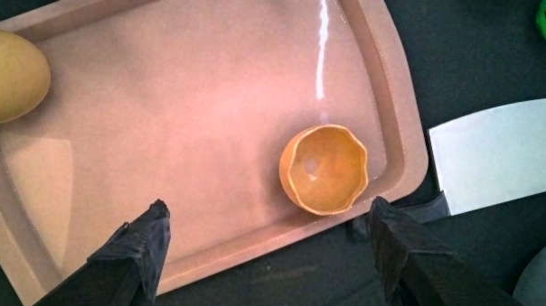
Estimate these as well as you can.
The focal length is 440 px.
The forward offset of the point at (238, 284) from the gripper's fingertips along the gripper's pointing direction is 0.032 m.
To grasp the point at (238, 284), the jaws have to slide left.
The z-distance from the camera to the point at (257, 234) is 0.229 m.
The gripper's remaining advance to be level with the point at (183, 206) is 0.056 m.
